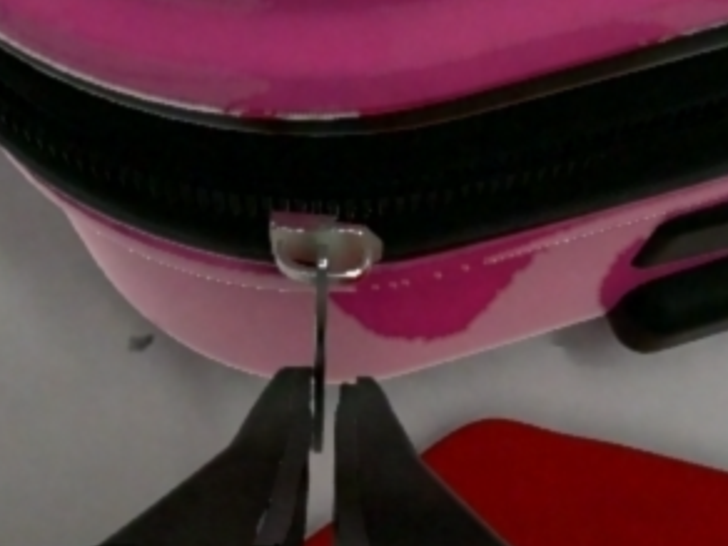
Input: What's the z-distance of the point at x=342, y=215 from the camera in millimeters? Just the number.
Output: 131
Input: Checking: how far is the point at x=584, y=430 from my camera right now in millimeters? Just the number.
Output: 242
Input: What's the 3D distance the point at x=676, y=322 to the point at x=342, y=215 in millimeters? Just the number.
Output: 104
